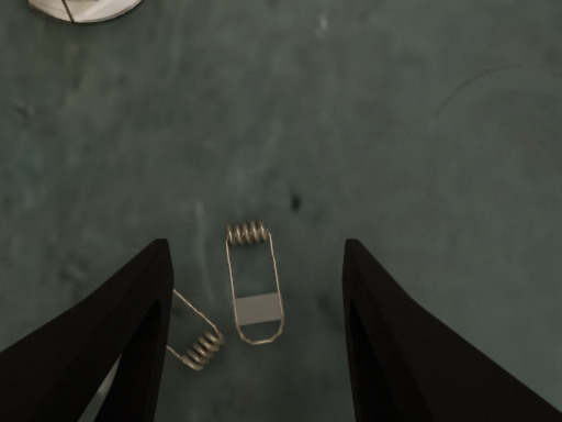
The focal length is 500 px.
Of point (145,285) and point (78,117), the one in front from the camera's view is point (145,285).
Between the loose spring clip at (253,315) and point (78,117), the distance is 9.1 cm.
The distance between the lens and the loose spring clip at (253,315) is 16.6 cm.
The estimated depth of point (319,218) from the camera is 17.2 cm.
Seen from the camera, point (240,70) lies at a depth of 17.6 cm.
